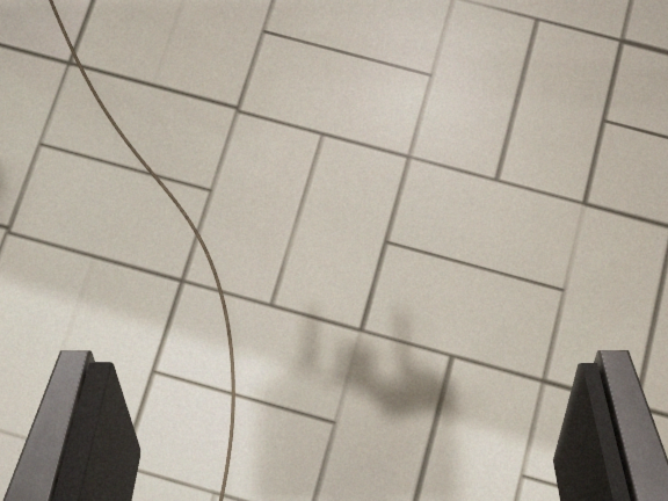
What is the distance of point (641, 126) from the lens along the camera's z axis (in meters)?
0.984

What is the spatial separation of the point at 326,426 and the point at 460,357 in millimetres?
159

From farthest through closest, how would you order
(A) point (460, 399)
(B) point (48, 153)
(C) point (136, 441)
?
(B) point (48, 153), (A) point (460, 399), (C) point (136, 441)

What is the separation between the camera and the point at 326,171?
0.977m

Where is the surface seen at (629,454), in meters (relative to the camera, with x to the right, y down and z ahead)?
(0.036, 0.025, 0.105)

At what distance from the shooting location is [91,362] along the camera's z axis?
118 mm

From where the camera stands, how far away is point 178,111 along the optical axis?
99.4 cm

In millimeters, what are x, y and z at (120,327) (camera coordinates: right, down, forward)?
(-228, 82, 944)

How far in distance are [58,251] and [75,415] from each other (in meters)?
0.891

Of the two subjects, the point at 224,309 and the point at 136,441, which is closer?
the point at 136,441

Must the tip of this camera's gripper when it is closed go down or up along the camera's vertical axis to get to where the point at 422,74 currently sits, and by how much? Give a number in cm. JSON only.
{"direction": "up", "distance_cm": 22.2}

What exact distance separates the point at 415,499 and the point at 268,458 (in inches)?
6.19

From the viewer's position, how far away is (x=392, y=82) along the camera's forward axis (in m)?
0.998

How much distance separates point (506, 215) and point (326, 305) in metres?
0.221

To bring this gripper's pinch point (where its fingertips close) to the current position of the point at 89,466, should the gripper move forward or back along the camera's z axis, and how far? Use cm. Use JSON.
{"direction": "back", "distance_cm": 1.8}

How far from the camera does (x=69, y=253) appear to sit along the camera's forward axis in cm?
96.2

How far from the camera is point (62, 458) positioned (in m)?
0.107

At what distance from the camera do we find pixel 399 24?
1.013 metres

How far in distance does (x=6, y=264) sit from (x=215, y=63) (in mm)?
320

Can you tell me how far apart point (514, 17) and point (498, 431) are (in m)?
0.470

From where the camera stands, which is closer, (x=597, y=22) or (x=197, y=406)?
(x=197, y=406)

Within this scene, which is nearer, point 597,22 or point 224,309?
point 224,309

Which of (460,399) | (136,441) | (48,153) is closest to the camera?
(136,441)

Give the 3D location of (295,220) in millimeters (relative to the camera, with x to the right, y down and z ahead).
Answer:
(-42, -32, 966)

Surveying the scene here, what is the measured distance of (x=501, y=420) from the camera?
0.918m

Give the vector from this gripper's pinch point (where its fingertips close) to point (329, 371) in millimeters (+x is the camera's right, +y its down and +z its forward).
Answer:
(-6, 106, 806)

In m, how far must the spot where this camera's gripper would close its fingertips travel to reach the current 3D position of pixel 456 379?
0.820
